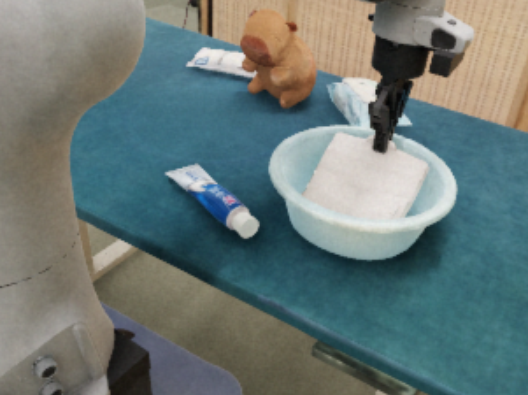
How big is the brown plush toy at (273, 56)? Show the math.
Real span: about 16.4 cm
Edge pixels: (240, 42), (315, 75)
Span in the image = sqrt((315 - 240)^2 + (75 - 42)^2) = 82 px
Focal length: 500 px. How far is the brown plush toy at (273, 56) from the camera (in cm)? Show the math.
Depth = focal length * real span / span in the image = 500 * 16.4 / 82 = 100.0 cm
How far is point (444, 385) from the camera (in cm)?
52.7
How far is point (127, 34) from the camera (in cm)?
28.7
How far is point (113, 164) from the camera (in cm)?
79.4
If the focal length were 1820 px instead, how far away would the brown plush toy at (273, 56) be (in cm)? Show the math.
Depth = focal length * real span / span in the image = 1820 * 16.4 / 82 = 364.0 cm
